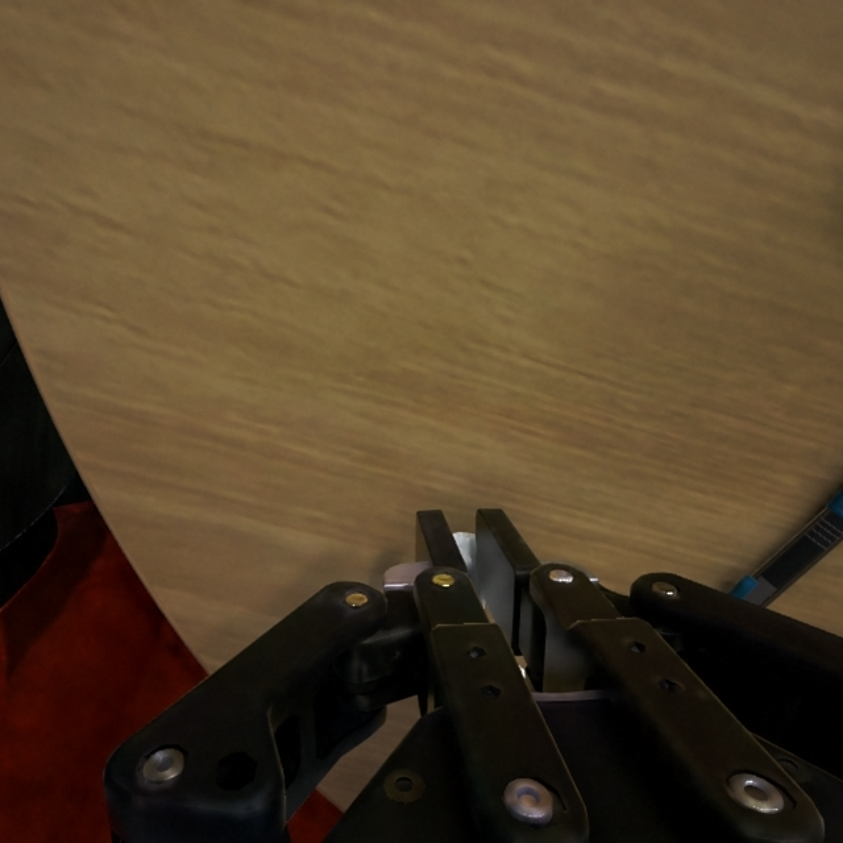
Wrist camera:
> The gripper should point straight at the blue pen. How far must it move in each in-plane direction? Give it in centimetres.
right: 11.6 cm, down: 1.2 cm
> Estimate the camera's range to the blue pen. Give it in centimetres.
around 19.2 cm
